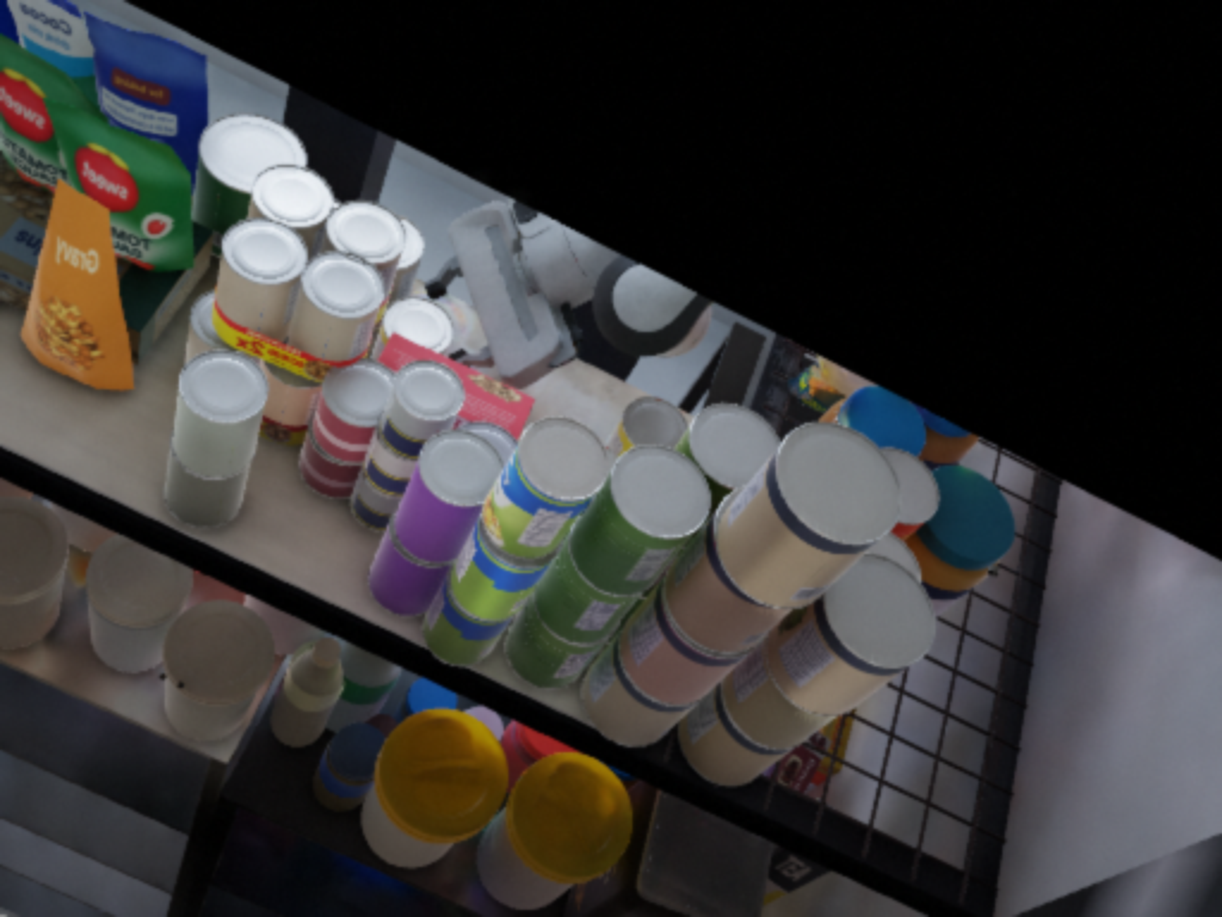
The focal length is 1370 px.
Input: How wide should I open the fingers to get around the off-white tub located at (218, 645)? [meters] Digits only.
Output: 0.13
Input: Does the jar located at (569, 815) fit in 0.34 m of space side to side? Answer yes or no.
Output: Yes.
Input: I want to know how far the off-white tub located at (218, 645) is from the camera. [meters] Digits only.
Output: 1.65
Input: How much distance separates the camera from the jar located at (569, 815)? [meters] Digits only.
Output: 1.77
